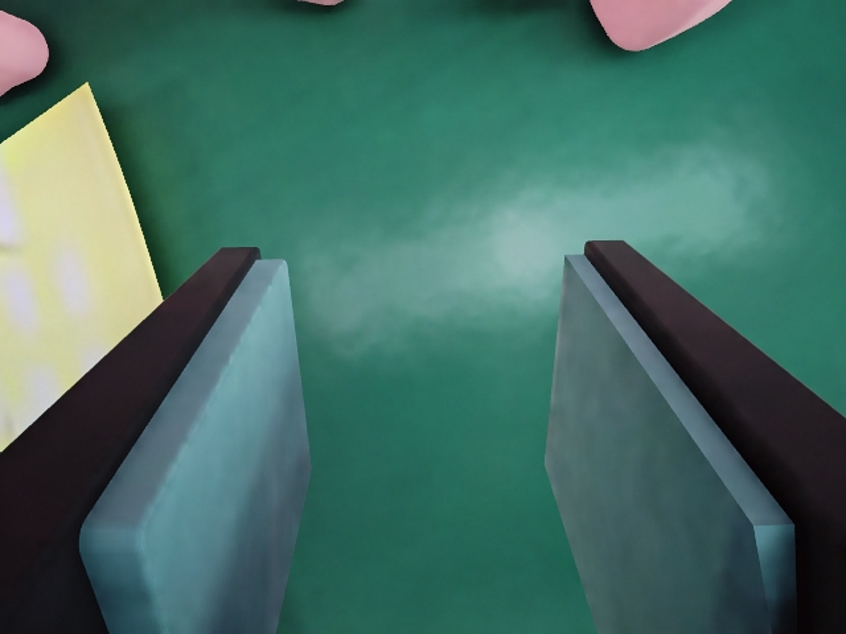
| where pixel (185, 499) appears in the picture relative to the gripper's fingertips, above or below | below |
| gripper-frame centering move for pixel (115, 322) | 8 cm left, 3 cm down |
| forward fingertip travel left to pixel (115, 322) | 7 cm |
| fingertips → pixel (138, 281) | 10 cm |
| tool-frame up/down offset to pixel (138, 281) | 2 cm down |
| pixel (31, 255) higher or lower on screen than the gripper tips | higher |
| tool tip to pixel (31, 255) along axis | 8 cm |
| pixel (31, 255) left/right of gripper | left |
